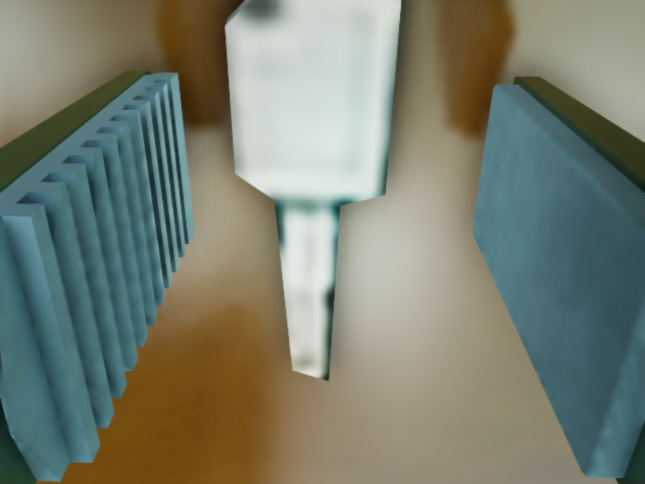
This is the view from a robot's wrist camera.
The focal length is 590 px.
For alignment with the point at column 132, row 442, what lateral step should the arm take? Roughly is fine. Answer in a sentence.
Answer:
The left-right offset of the point at column 132, row 442 with respect to the end effector is 2 inches left.
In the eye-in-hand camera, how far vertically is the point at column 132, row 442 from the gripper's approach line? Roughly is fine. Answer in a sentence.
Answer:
To line the gripper up with the point at column 132, row 442 in its own frame, it must move 4 inches down.
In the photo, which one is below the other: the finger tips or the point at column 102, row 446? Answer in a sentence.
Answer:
In the photo, the point at column 102, row 446 is below the finger tips.
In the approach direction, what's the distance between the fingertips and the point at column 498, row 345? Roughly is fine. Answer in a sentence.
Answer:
Ignoring sideways offset, the point at column 498, row 345 is ahead of the fingertips along the gripper's axis by 1 inch.
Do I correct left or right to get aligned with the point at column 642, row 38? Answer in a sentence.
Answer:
Relative to the gripper, the point at column 642, row 38 is on the right.
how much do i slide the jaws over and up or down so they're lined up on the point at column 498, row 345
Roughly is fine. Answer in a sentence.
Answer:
To point right at the point at column 498, row 345, I need to shift 1 inch right and 2 inches down.
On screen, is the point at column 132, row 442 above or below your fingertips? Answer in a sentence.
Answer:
In the image, the point at column 132, row 442 is below the fingertips.
